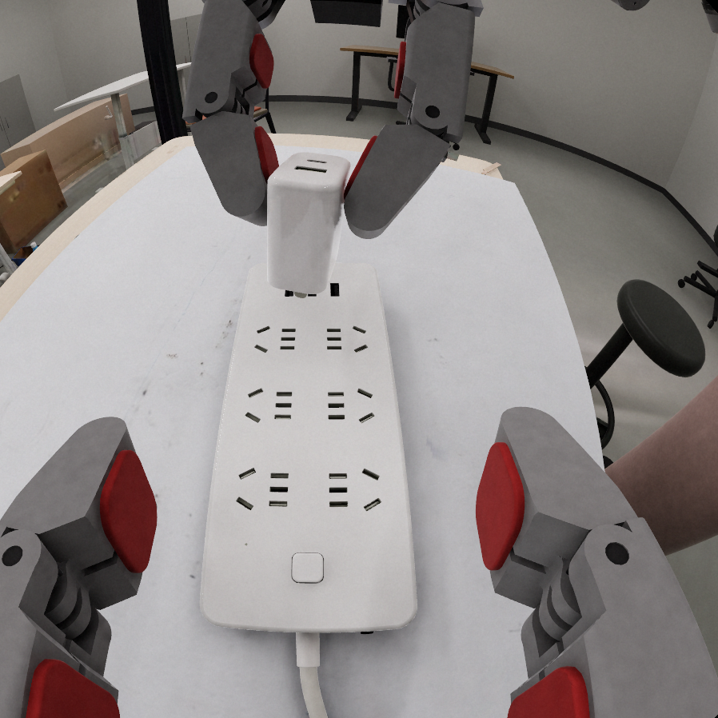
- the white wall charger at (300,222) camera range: 13cm
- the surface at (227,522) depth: 13cm
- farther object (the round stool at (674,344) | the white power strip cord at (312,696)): the round stool
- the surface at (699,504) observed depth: 23cm
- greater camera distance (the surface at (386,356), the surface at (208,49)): the surface at (386,356)
